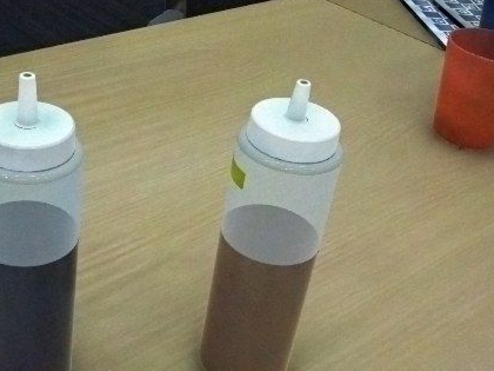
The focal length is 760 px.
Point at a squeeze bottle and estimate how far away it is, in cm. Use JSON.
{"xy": [31, 343], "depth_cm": 34.8}
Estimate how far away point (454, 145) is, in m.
0.66
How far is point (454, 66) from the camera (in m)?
0.63
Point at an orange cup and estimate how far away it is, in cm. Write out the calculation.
Position in the image: (478, 95)
Opposite edges: (467, 148), (489, 29)
Size in the image = √((489 − 467)² + (148 − 29)²) = 121 px
Physical size ≈ 10.7 cm
Distance from the camera = focal length × physical size ÷ size in the image = 760 × 10.7 ÷ 121 = 67.2 cm
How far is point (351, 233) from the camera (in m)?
0.53
